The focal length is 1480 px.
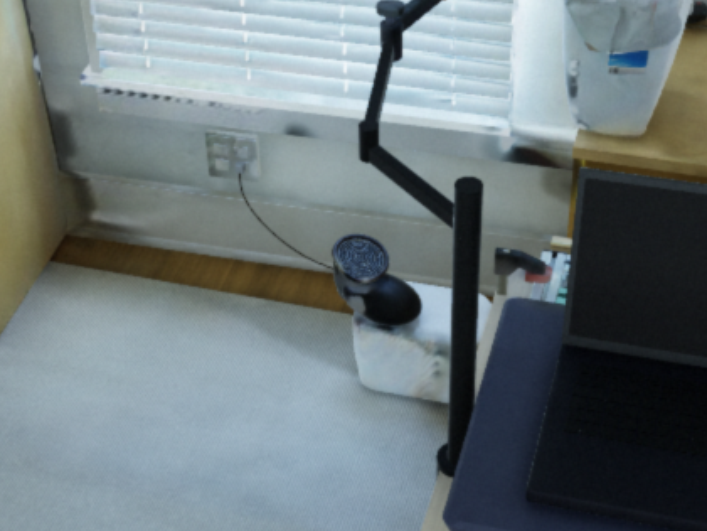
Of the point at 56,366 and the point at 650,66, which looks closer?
the point at 650,66

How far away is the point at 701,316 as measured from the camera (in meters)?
1.725

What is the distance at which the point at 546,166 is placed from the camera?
3.025 metres

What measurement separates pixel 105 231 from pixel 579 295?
6.297 ft

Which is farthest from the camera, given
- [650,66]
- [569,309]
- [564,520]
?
[650,66]

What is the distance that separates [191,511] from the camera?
282.0 centimetres

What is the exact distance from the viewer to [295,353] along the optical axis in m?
3.156

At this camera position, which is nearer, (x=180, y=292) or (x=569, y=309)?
(x=569, y=309)

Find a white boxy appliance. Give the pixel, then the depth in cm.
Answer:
(414, 364), 296.5 cm

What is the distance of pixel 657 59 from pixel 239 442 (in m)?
1.175

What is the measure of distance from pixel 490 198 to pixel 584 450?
1540 mm

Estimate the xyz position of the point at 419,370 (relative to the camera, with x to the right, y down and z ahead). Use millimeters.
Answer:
(133, 209, 2971)

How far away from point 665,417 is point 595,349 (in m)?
0.134

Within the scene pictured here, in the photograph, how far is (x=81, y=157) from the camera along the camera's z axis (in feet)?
11.072

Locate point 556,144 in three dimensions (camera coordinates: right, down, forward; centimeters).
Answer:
(40.9, -24.5, 298.5)

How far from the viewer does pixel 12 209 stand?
10.492 ft

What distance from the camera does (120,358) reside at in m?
3.155

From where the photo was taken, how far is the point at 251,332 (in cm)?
320.8
